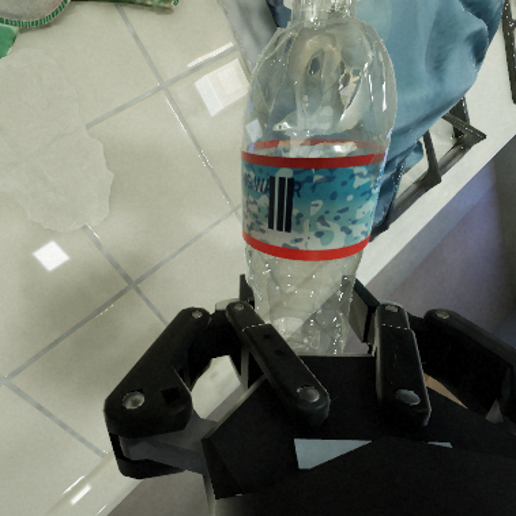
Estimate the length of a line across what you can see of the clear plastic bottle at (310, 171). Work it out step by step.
Real size ≈ 5.7 cm
Edge pixels: (239, 157), (379, 186)
Size in the image = √((379 - 239)² + (186 - 157)²) = 143 px
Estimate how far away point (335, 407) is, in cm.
8.1
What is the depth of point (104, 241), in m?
0.220
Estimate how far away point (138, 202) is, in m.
0.227
